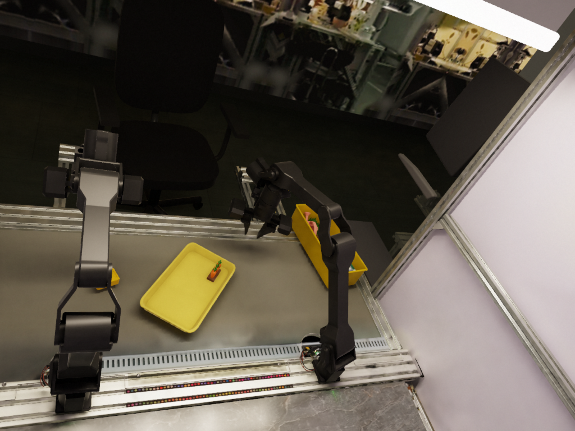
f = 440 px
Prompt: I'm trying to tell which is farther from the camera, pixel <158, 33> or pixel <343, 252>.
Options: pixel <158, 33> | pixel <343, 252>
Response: pixel <158, 33>

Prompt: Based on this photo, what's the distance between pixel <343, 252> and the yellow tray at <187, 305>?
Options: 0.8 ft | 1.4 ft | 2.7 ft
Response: 1.4 ft

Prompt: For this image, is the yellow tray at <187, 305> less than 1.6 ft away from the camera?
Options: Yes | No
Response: No

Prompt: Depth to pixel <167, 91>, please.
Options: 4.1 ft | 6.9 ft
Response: 6.9 ft

